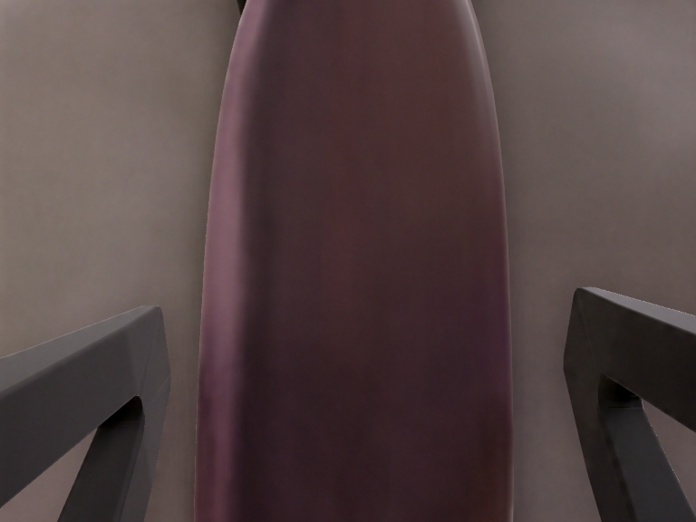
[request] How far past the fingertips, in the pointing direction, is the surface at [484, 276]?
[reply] 0.7 centimeters
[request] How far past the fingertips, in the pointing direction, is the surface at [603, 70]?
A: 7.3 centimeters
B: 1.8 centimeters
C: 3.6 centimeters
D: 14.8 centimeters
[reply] A
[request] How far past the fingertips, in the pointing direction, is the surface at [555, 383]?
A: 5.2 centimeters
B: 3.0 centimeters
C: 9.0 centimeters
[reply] B
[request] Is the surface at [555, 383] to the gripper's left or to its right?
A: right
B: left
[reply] A
